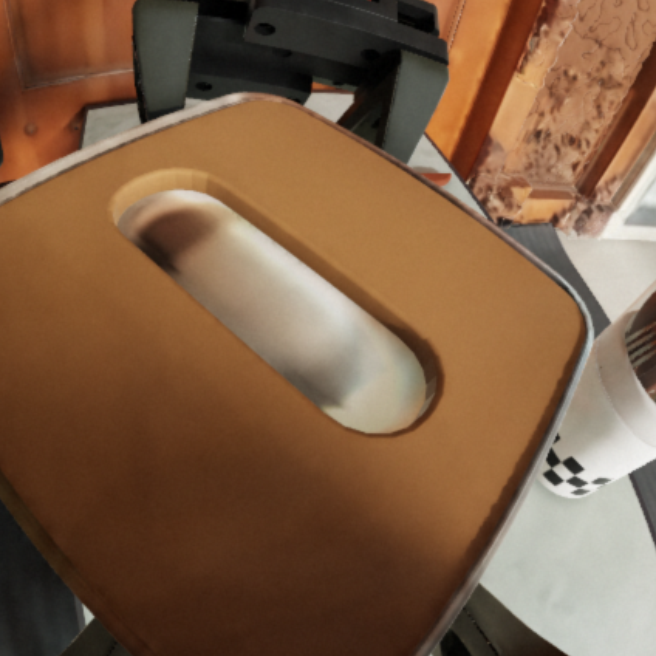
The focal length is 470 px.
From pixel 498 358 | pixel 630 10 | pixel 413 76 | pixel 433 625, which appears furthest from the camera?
pixel 630 10

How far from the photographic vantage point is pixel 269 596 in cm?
5.3

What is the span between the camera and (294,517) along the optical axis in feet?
0.20

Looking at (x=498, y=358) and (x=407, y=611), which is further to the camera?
(x=498, y=358)

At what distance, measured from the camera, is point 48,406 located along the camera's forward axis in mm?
60

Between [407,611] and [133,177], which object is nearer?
[407,611]

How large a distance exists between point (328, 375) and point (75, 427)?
0.04 meters

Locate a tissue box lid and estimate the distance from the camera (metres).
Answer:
[183,551], 0.053 metres

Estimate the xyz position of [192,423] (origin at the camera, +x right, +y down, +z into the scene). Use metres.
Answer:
(-0.020, 0.014, 0.065)

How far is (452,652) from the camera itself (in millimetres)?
77

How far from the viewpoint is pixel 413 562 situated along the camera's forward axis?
60mm

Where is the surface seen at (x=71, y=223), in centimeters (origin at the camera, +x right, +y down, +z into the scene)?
(-5.1, -2.2, 8.2)

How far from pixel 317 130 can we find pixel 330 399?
7.9cm

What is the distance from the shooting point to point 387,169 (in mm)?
118

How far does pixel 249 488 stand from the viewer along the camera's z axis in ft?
0.20

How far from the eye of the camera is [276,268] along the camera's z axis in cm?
9.7
